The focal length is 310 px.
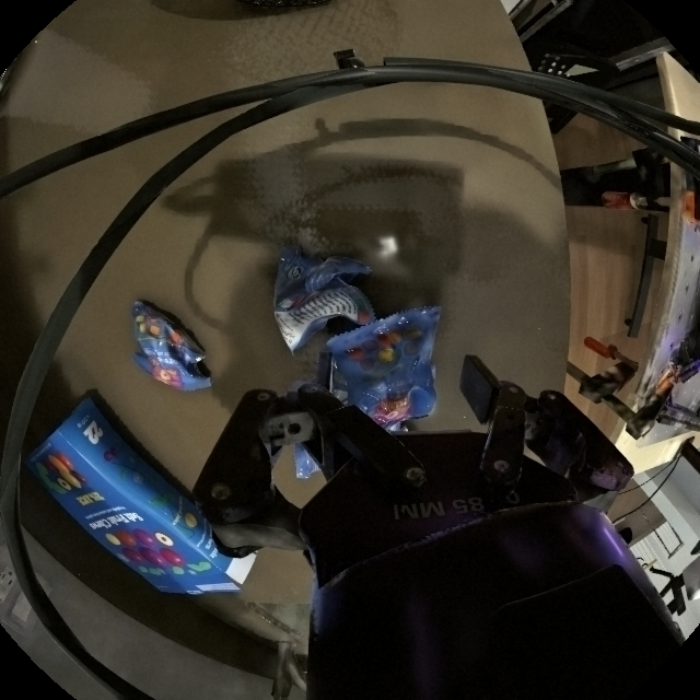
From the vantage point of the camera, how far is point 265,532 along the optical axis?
0.224 ft

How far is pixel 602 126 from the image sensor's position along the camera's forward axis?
0.79 meters

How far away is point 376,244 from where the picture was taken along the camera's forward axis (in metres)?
0.17

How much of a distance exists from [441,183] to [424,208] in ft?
0.06

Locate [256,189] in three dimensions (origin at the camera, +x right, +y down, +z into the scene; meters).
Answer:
(-0.056, -0.096, 0.160)

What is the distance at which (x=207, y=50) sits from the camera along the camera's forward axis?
0.382ft

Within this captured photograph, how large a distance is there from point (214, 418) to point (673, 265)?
531mm

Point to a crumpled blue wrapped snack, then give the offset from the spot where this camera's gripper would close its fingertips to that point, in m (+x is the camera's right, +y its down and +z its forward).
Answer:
(327,295), offset (-0.039, -0.037, -0.005)

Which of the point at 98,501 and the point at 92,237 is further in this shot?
the point at 98,501

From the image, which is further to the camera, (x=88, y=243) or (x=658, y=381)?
(x=658, y=381)

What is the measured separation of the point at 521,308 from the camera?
0.626ft

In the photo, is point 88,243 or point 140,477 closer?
point 88,243

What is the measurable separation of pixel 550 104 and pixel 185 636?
1.73 meters

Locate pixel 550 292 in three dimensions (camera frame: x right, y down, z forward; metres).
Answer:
(0.145, -0.041, 0.186)

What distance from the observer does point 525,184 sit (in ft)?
0.51

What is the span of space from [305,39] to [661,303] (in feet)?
1.52

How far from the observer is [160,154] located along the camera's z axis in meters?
0.15

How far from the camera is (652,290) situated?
3.581ft
